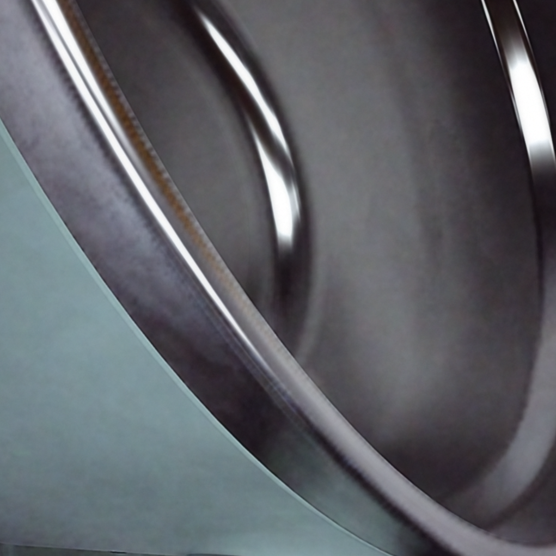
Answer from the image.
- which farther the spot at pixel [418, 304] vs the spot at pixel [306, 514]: The spot at pixel [418, 304].
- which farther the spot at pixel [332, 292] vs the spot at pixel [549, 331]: The spot at pixel [332, 292].
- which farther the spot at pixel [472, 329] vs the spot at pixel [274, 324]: The spot at pixel [274, 324].
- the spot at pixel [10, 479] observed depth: 70 millimeters.
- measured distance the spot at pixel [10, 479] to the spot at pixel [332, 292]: 125 millimeters.
